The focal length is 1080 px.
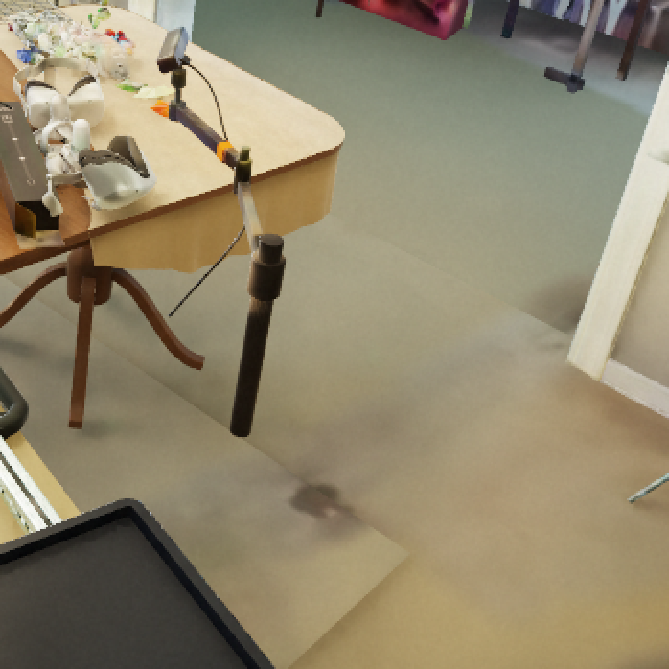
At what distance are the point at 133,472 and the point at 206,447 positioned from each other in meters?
0.210

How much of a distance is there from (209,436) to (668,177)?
4.575 feet

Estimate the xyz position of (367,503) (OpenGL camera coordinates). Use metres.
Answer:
(0.077, -0.415, -2.732)

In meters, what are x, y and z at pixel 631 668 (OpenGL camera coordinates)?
(0.637, -0.718, -2.462)

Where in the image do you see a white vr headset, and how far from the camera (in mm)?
(119, 175), 2016 mm

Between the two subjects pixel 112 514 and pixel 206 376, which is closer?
pixel 112 514

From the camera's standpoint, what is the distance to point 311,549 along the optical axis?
2.562 m

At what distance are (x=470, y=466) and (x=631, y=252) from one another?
772mm

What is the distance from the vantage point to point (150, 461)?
2703 mm

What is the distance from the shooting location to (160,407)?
2874mm

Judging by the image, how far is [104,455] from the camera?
2691 millimetres

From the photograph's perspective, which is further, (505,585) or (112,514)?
(505,585)

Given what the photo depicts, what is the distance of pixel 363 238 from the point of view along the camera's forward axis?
3808mm

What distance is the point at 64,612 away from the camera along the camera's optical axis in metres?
1.075

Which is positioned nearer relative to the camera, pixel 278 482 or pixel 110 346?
pixel 278 482

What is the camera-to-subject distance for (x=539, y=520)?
2791 mm

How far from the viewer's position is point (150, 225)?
7.145 feet

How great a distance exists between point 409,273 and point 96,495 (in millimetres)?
1485
